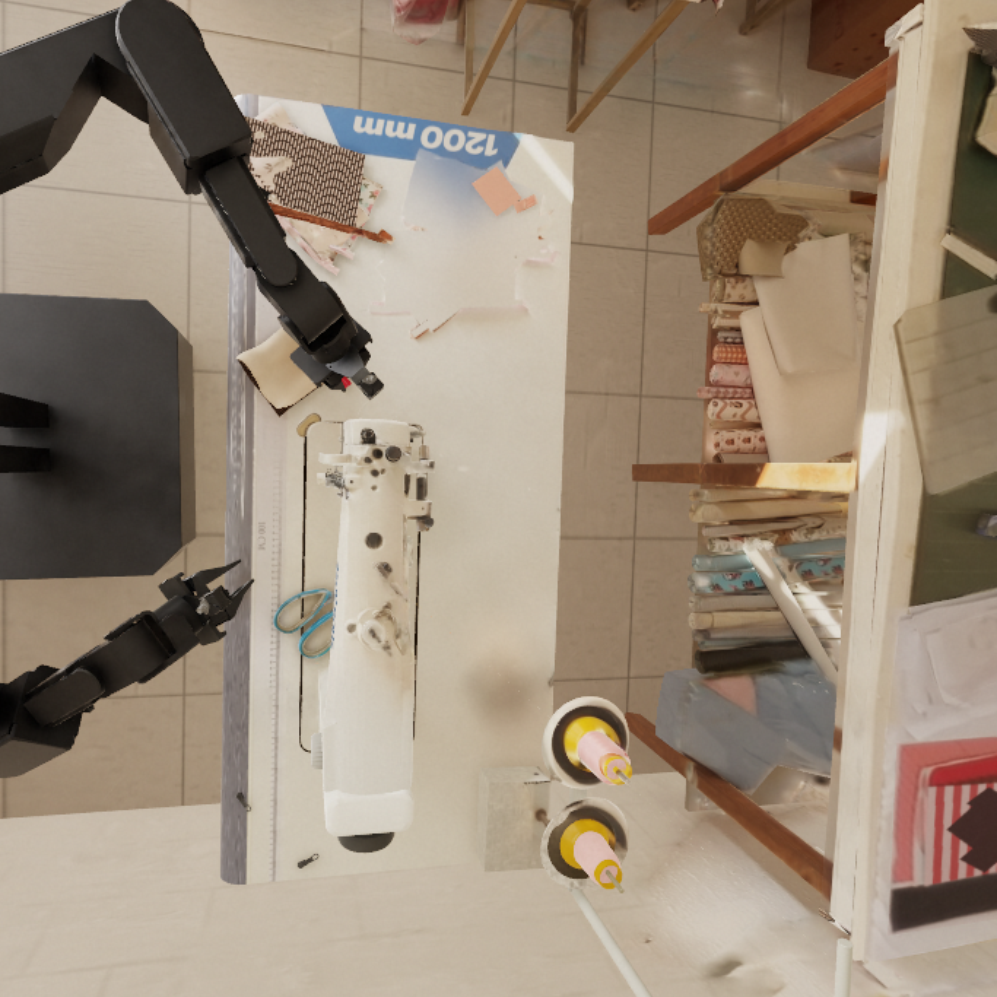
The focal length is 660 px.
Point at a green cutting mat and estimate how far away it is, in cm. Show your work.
Pixel: (948, 565)
Edge pixels: (952, 487), (952, 598)
Span in pixels = 598 - 487 = 111 px
Real span ≈ 18.7 cm
Distance from the camera = focal length * real span / span in pixels = 660 * 18.7 / 111 = 111.2 cm
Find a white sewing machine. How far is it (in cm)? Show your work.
Pixel: (377, 767)
Edge pixels: (362, 834), (371, 419)
Span in pixels = sqrt((371 - 362)^2 + (834 - 419)^2) = 415 px
Real span ≈ 52.0 cm
Distance from the camera = focal length * real span / span in pixels = 660 * 52.0 / 415 = 82.7 cm
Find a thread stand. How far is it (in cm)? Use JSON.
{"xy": [609, 717], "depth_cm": 92.5}
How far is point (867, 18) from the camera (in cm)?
179.0
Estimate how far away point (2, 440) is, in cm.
138.7
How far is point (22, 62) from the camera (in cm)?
67.1
